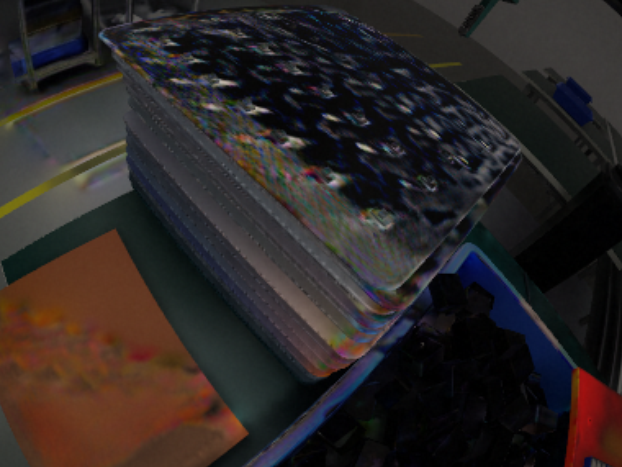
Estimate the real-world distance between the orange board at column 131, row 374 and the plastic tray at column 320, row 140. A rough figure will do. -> About 11 inches.
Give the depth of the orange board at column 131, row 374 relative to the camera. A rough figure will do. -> About 11 inches.
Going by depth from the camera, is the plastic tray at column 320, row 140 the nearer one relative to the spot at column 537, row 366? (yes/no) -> Yes.
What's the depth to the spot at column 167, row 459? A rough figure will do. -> About 10 inches.
